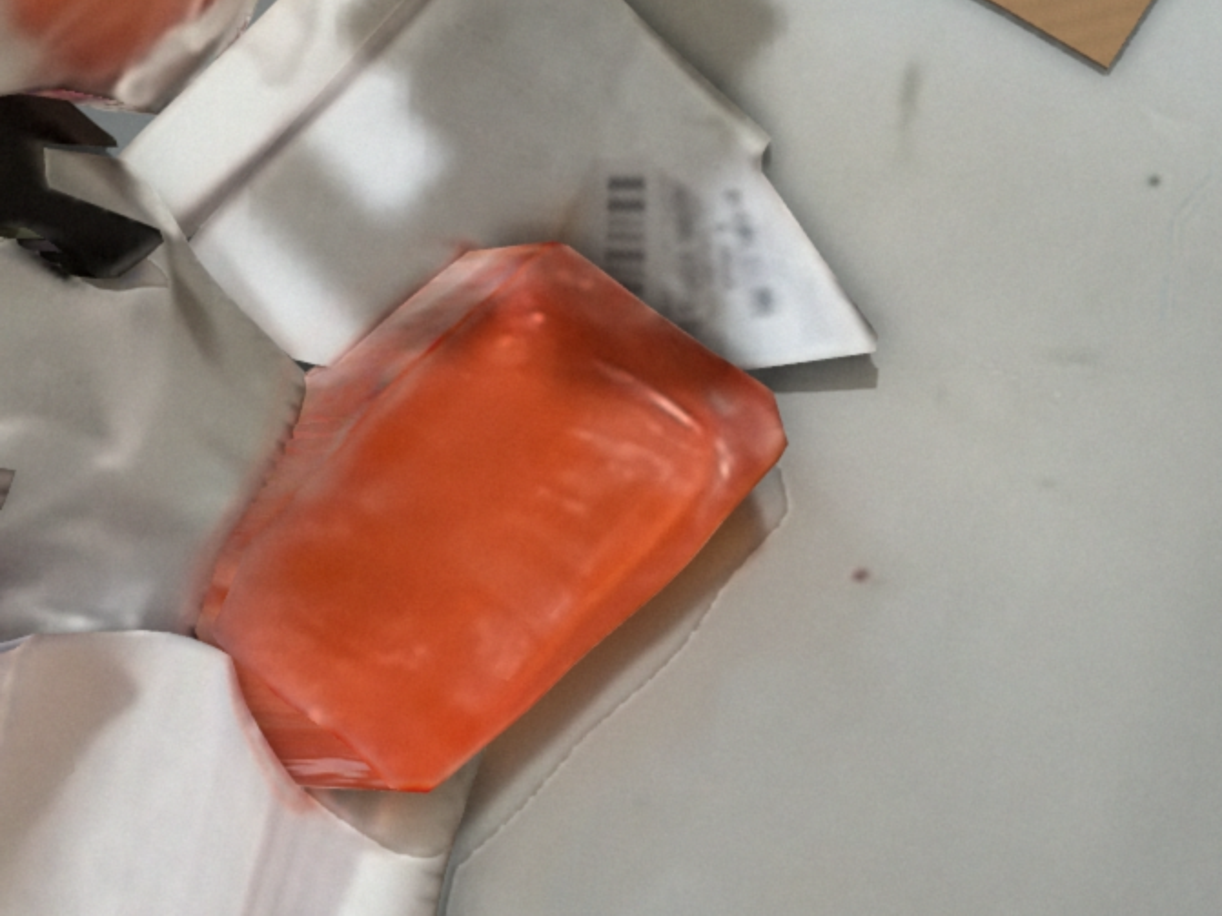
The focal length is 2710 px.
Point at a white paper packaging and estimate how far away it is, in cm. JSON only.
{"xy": [390, 142], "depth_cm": 91.4}
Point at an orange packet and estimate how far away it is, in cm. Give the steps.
Location: (481, 583)
Opposite edges: (244, 697), (664, 317)
Size in the image = √((664 - 244)² + (697 - 317)²) = 566 px
Physical size ≈ 17.9 cm
Distance = focal length × physical size / size in the image = 2710 × 17.9 / 566 = 85.7 cm
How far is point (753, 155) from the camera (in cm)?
90.7
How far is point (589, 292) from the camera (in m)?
0.877
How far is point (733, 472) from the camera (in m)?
0.867
